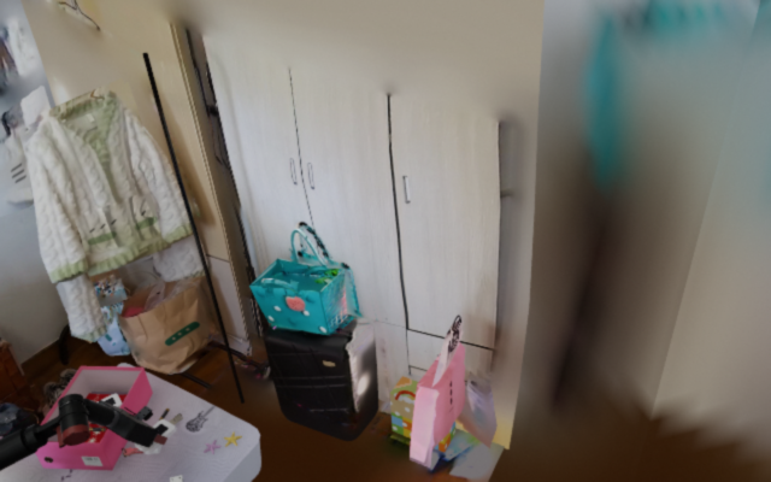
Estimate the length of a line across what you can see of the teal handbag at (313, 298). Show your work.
True span ≈ 33.8 cm
Opposite edges: (270, 265), (343, 321)
Span in the image = √((343 - 270)² + (321 - 265)²) = 92 px
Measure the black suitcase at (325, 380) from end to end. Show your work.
True span ≈ 39.6 cm
Opposite edges: (274, 387), (376, 374)
Span in the image = √((376 - 274)² + (387 - 374)²) = 103 px
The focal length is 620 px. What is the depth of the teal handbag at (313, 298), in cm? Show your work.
Distance = focal length · true span / span in the image = 620 · 33.8 / 92 = 227.8 cm
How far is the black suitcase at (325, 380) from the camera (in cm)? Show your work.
Distance = focal length · true span / span in the image = 620 · 39.6 / 103 = 238.4 cm
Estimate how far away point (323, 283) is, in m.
2.15
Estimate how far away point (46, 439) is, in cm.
134.6
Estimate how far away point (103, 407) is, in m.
1.42
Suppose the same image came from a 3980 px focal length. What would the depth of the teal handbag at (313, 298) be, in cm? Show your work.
Distance = focal length · true span / span in the image = 3980 · 33.8 / 92 = 1462.2 cm
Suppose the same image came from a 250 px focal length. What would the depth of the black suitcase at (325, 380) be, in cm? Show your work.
Distance = focal length · true span / span in the image = 250 · 39.6 / 103 = 96.1 cm
